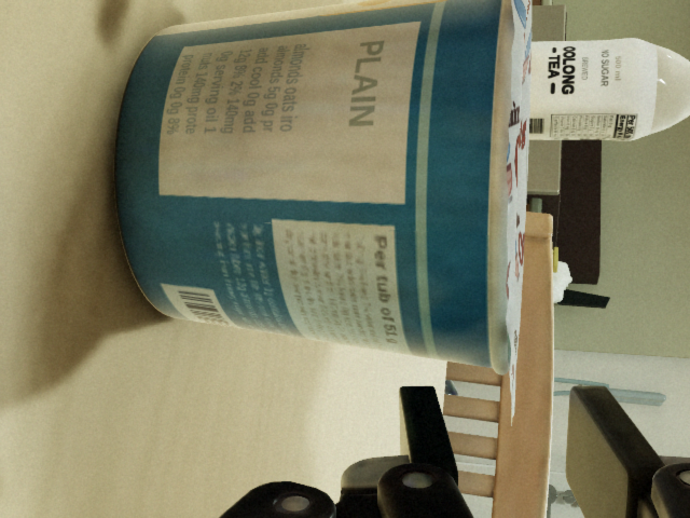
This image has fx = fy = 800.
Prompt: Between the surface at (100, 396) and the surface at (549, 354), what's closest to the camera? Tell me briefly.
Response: That would be the surface at (100, 396).

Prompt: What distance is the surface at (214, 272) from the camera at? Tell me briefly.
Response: The surface at (214, 272) sits about 16.6 centimetres away.

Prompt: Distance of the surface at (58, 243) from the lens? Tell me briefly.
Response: It's about 14.9 centimetres away.

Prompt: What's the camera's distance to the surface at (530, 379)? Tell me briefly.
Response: 99.4 centimetres or so.

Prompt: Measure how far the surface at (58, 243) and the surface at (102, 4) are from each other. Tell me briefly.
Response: 5.0 centimetres

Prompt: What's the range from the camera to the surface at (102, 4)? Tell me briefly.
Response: Its depth is about 16.0 centimetres.

